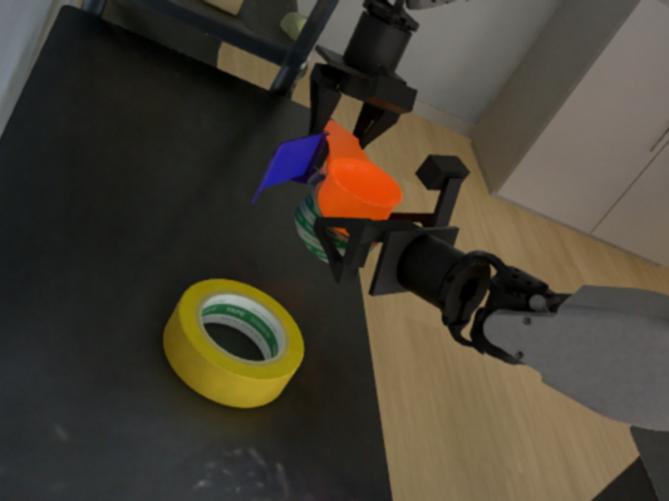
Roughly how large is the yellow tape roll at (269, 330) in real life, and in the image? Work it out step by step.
True span ≈ 11.3 cm
Edge pixels: (174, 310), (291, 377)
Span in the image = √((291 − 174)² + (377 − 310)²) = 135 px
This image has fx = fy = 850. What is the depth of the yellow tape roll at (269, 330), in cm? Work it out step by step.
Depth = focal length × true span / span in the image = 850 × 11.3 / 135 = 71.1 cm
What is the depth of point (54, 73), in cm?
95.2
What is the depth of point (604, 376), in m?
0.663
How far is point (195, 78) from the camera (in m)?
1.109
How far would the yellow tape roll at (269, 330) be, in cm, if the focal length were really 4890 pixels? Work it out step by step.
Depth = focal length × true span / span in the image = 4890 × 11.3 / 135 = 409.3 cm
